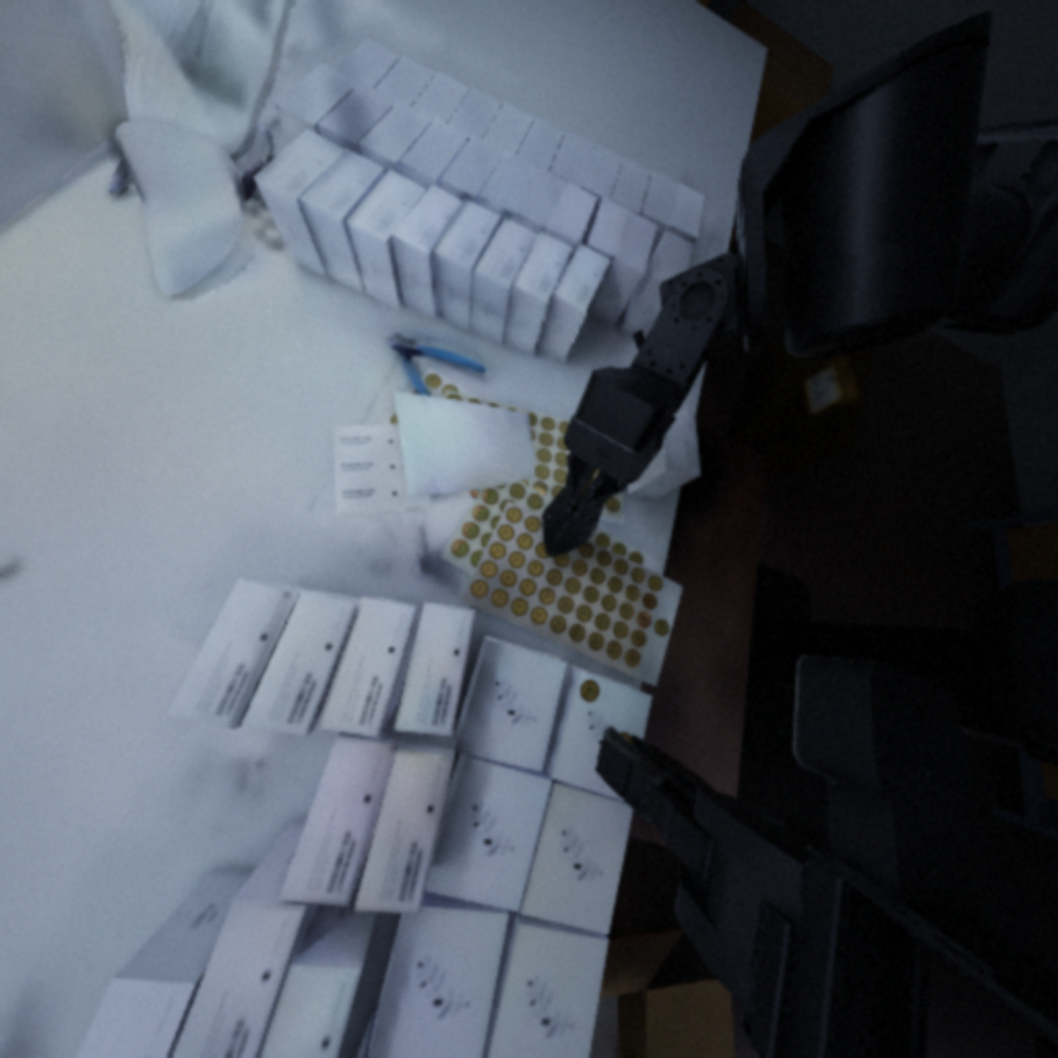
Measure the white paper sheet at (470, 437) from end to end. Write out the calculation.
Actual size ≈ 16.7 cm
Edge pixels: (401, 443), (530, 432)
Apparent size = √((530 − 401)² + (443 − 432)²) = 129 px
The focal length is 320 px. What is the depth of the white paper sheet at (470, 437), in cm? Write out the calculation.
Distance from the camera = focal length × actual size / apparent size = 320 × 16.7 / 129 = 41.4 cm
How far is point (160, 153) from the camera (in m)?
0.385
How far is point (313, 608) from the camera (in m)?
0.263
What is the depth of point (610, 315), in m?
0.509
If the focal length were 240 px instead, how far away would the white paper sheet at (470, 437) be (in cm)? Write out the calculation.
Distance from the camera = focal length × actual size / apparent size = 240 × 16.7 / 129 = 31.1 cm
